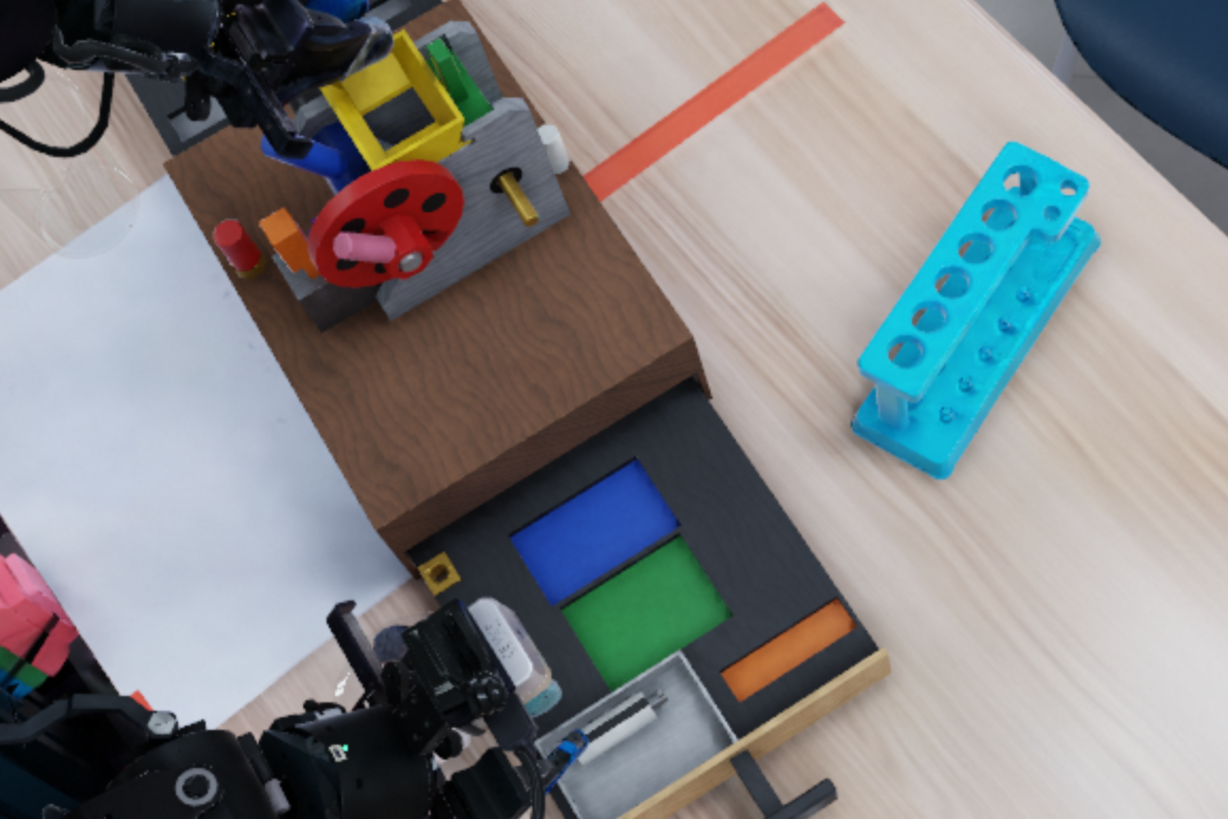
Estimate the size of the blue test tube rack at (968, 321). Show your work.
True size ≈ 17.1 cm
Edges: (883, 449), (1067, 168)
Size in pixels = √((1067 − 883)² + (449 − 168)²) = 336 px
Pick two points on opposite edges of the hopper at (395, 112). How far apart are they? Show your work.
True size ≈ 4.8 cm
Edges: (354, 140), (441, 82)
Size in pixels = √((441 − 354)² + (140 − 82)²) = 105 px
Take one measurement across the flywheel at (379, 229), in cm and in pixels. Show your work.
True size ≈ 7.7 cm
Edges: (313, 263), (461, 189)
Size in pixels = √((461 − 313)² + (263 − 189)²) = 165 px
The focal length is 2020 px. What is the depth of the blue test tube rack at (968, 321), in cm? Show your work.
Distance from the camera = focal length × true size ÷ size in pixels = 2020 × 17.1 ÷ 336 = 102.8 cm
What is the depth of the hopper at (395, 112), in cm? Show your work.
Distance from the camera = focal length × true size ÷ size in pixels = 2020 × 4.8 ÷ 105 = 92.3 cm
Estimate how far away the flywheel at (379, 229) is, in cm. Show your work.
Distance from the camera = focal length × true size ÷ size in pixels = 2020 × 7.7 ÷ 165 = 94.3 cm
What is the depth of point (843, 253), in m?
1.098
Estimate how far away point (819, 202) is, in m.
1.112
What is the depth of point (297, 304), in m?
1.031
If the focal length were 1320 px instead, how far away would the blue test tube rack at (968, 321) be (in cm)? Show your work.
Distance from the camera = focal length × true size ÷ size in pixels = 1320 × 17.1 ÷ 336 = 67.2 cm
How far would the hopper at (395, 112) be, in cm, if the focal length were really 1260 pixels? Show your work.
Distance from the camera = focal length × true size ÷ size in pixels = 1260 × 4.8 ÷ 105 = 57.6 cm
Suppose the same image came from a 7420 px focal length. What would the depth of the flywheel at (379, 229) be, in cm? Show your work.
Distance from the camera = focal length × true size ÷ size in pixels = 7420 × 7.7 ÷ 165 = 346.3 cm
